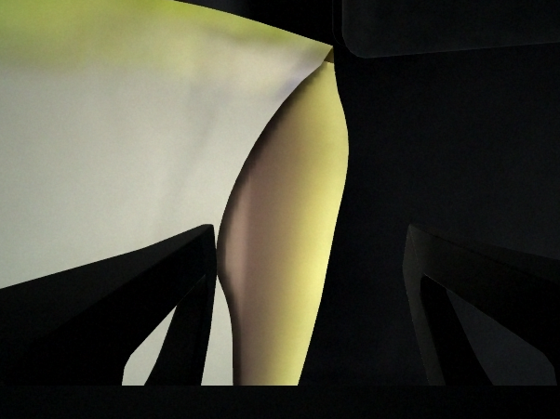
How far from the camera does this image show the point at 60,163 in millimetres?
141

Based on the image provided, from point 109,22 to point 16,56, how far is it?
0.089 feet

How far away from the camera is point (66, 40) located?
0.385 feet

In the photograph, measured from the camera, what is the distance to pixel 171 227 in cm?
15.9

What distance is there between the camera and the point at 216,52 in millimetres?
120

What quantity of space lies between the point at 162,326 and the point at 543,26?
0.714 metres

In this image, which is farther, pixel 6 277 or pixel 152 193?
pixel 6 277

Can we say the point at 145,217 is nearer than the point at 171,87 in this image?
No

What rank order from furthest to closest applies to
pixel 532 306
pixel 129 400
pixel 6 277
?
1. pixel 6 277
2. pixel 532 306
3. pixel 129 400

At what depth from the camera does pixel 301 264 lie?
0.587 feet

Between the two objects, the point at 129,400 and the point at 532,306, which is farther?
the point at 532,306

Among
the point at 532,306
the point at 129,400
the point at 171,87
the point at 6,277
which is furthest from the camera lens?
the point at 6,277

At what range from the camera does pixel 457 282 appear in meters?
0.083

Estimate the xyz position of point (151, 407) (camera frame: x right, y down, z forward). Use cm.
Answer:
(-0.9, 1.5, 3.3)

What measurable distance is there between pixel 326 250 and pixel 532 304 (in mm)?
115

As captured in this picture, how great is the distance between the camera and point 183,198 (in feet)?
0.496

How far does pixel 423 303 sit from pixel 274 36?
0.077 metres

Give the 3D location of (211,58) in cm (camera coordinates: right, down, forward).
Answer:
(-1.8, -4.0, 12.1)

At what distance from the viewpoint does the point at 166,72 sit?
0.122m

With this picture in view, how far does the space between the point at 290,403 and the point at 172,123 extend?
0.111m

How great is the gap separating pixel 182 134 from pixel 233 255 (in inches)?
2.27

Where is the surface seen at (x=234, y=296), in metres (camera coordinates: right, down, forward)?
(-0.019, 0.037, 0.191)

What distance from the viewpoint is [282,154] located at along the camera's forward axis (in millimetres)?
145
